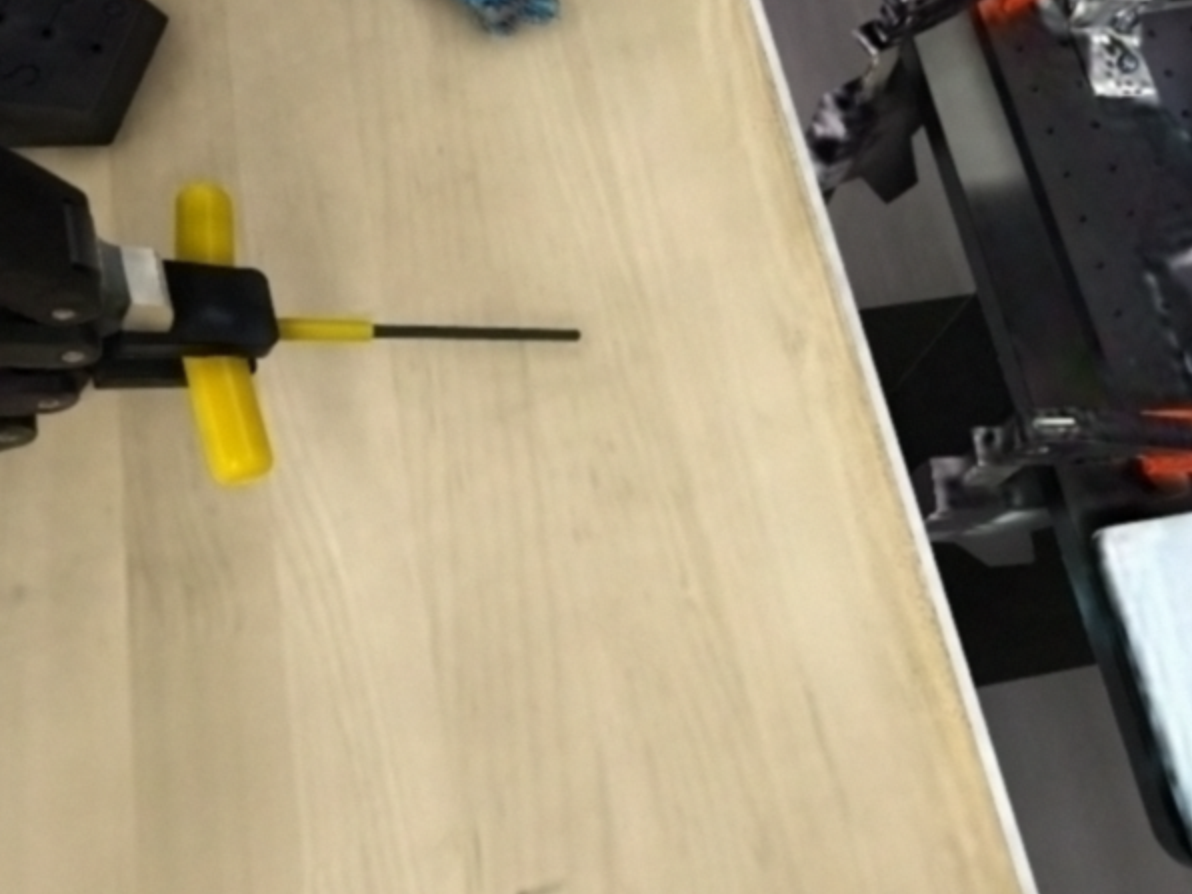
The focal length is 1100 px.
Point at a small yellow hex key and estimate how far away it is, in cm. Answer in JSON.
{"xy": [239, 445], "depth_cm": 25.4}
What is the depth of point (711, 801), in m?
0.311
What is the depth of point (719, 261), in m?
0.377
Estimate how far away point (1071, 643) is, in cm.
106.9
